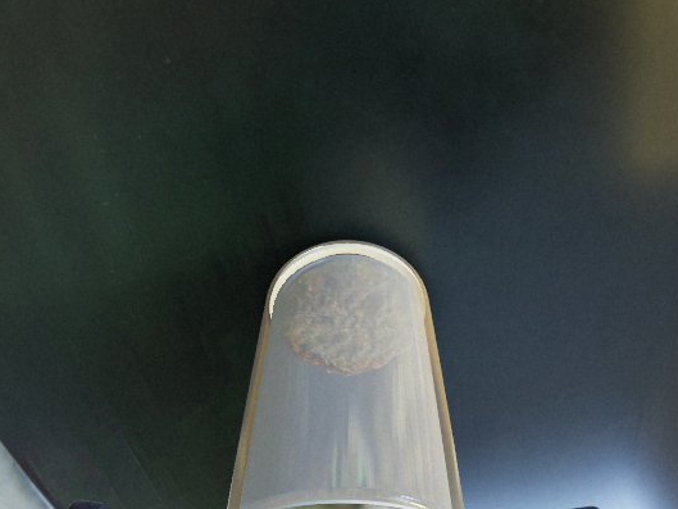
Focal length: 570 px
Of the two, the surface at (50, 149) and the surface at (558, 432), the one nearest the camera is the surface at (50, 149).
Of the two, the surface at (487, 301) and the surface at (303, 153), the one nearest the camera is the surface at (303, 153).
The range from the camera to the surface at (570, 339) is 165 mm.
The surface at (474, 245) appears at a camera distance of 147 mm.
